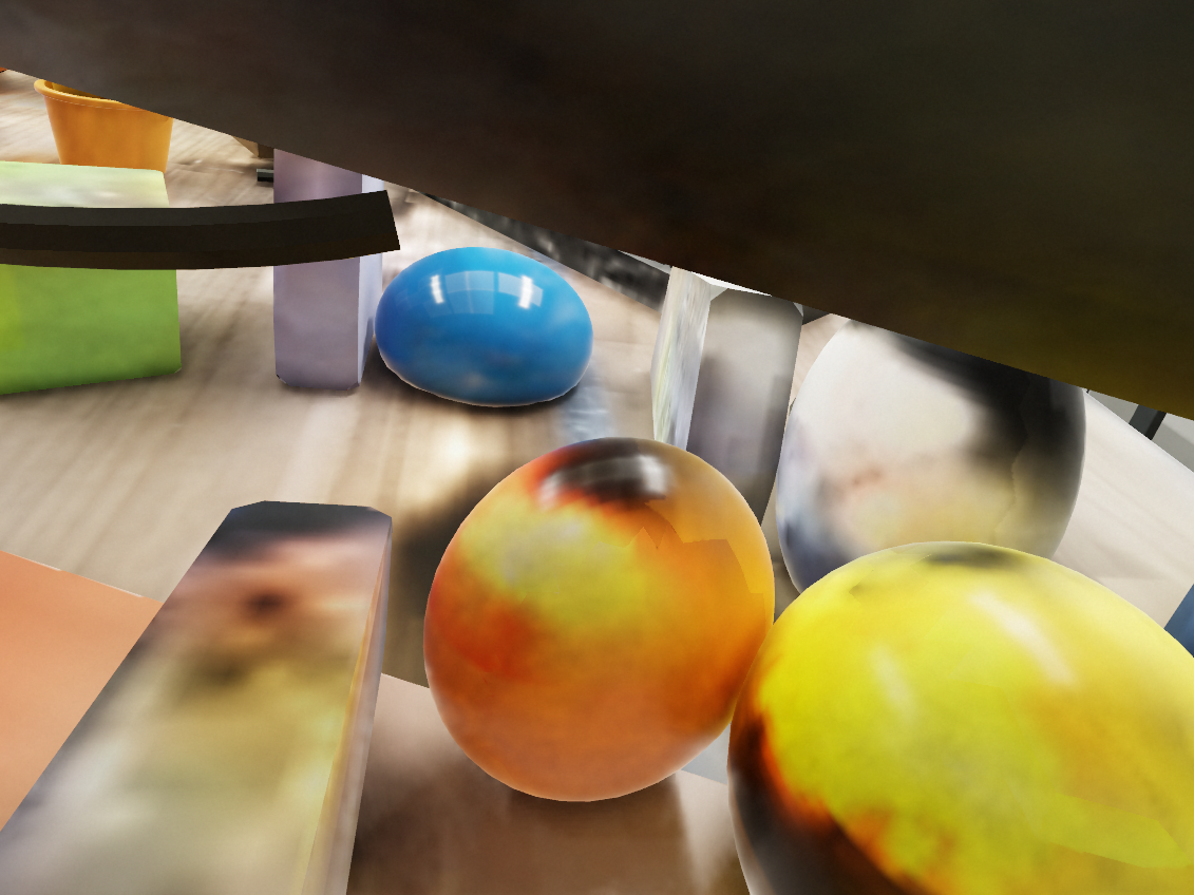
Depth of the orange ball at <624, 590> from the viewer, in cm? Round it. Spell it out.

twelve centimetres

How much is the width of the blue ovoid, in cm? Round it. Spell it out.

seven centimetres

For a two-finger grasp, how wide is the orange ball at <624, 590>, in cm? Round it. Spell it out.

five centimetres

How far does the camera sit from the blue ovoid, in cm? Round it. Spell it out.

twenty-six centimetres

